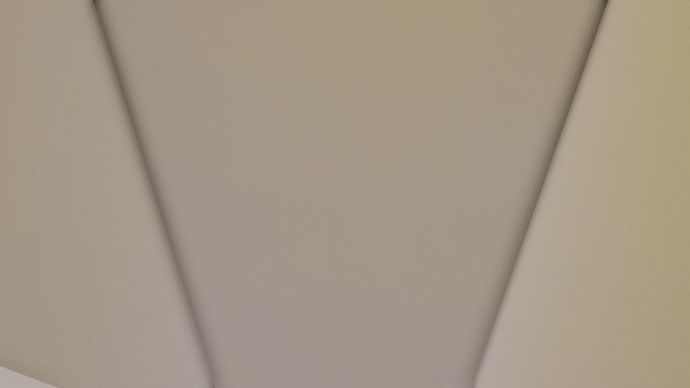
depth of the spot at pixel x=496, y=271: 76 mm.
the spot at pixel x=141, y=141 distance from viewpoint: 71 mm.
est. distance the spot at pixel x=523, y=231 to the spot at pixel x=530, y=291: 10 mm.
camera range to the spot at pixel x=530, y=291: 61 mm.
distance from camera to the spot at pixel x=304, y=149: 67 mm.
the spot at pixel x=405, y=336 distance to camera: 91 mm.
